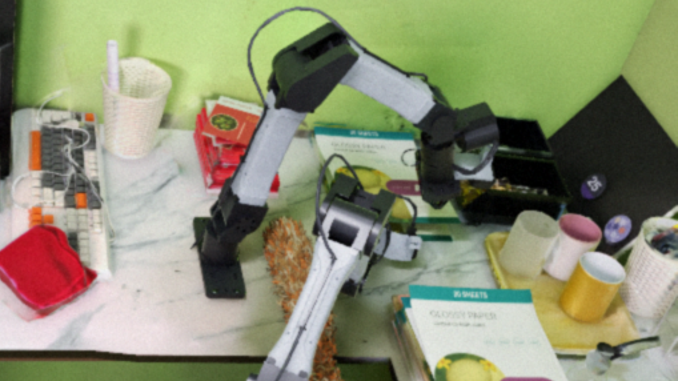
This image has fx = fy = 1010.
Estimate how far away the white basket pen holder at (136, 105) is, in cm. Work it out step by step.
True span ≈ 18.8 cm
Opposite edges: (136, 60), (136, 159)
Span in the image = 159 − 60 = 99 px
Depth = focal length × true span / span in the image = 1010 × 18.8 / 99 = 191.8 cm
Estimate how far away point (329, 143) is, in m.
2.07
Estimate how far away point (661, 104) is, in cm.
198.3
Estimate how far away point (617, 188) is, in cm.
199.9
